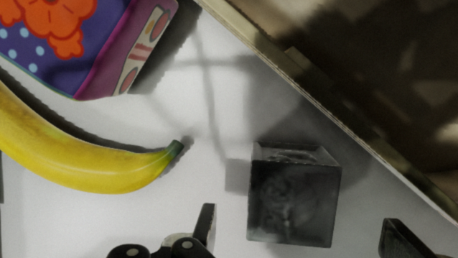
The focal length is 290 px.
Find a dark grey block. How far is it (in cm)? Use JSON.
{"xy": [308, 177], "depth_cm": 17.9}
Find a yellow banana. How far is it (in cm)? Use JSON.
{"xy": [64, 160], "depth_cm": 20.4}
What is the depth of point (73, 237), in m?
0.259
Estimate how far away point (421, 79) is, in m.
0.206
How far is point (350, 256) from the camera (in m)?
0.244
